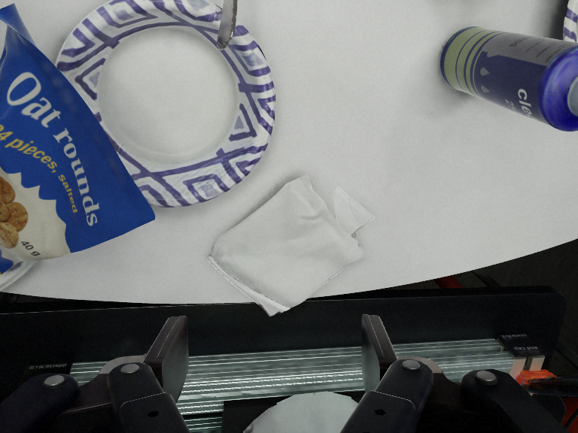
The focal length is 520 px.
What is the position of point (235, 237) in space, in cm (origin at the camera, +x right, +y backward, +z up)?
(-4.6, -45.2, -1.8)

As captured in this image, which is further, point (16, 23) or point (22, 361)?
point (22, 361)

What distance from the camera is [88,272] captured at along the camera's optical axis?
442mm

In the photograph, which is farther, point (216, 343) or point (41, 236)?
point (216, 343)

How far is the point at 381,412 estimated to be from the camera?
11.6 cm

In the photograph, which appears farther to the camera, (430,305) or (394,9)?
(430,305)

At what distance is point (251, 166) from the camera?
0.39m

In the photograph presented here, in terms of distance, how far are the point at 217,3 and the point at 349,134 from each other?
0.15 m

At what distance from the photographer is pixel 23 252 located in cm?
34.8

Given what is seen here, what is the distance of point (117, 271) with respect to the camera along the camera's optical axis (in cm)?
44.7

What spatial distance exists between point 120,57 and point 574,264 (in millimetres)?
1609

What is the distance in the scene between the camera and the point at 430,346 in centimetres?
54.3

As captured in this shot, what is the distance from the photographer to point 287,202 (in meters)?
0.43

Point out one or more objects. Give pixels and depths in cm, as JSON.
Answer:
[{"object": "utensil", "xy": [231, 16], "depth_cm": 28.6}, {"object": "white napkin", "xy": [287, 247], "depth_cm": 46.1}, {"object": "purple spray bottle", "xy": [527, 68], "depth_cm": 32.5}]

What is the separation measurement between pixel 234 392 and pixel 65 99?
1.021 feet

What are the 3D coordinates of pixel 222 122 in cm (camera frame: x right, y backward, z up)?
(-5.2, -41.2, 7.4)

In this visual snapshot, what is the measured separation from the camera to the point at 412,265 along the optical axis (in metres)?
0.51

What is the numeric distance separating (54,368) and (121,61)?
0.27m
